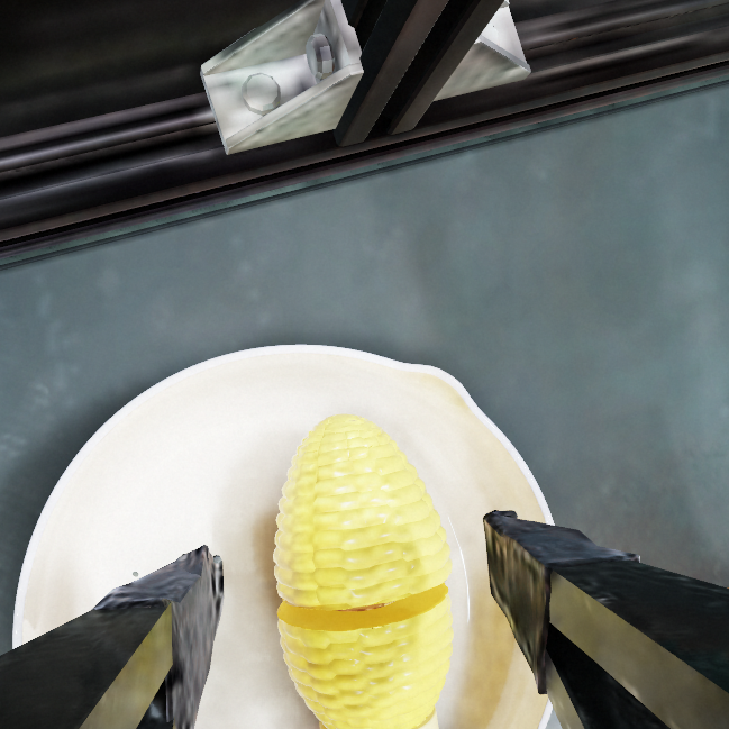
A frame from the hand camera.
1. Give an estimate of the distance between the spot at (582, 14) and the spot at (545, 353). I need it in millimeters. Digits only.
85
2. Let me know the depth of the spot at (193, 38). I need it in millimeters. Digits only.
183
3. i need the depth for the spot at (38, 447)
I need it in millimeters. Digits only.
198
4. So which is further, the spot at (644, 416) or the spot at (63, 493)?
spot at (644, 416)
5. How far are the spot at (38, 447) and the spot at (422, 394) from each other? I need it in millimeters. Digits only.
90
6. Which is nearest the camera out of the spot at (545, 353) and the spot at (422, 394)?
spot at (422, 394)
